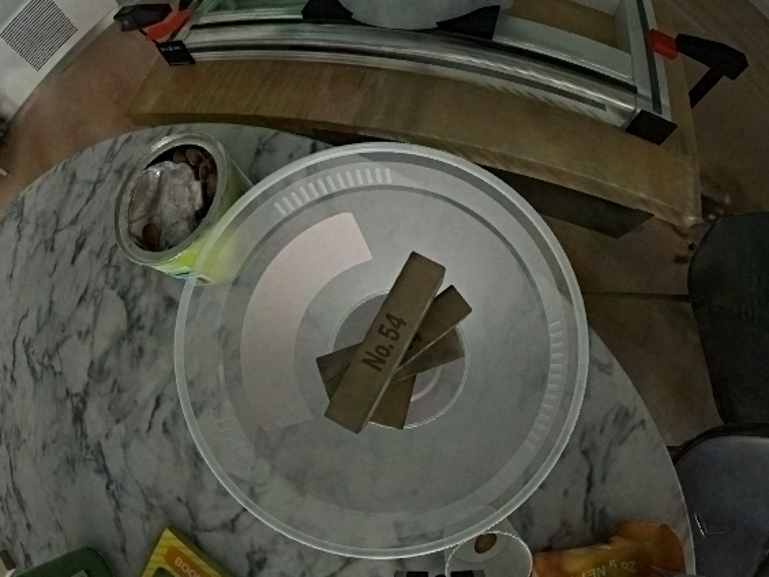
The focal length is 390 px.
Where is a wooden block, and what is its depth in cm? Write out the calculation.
Pixel: (389, 328)
Endpoints: (342, 425), (430, 259)
Apparent size = √((430 - 342)² + (425 - 259)²) = 188 px
Real size ≈ 7.3 cm
Distance from the camera = focal length × real size / apparent size = 390 × 7.3 / 188 = 15.1 cm
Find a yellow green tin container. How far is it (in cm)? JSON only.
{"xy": [138, 205], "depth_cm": 19.1}
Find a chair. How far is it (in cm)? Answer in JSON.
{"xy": [766, 311], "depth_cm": 53.6}
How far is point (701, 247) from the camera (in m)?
0.51
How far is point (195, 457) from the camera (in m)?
0.22
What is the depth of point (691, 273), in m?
0.53
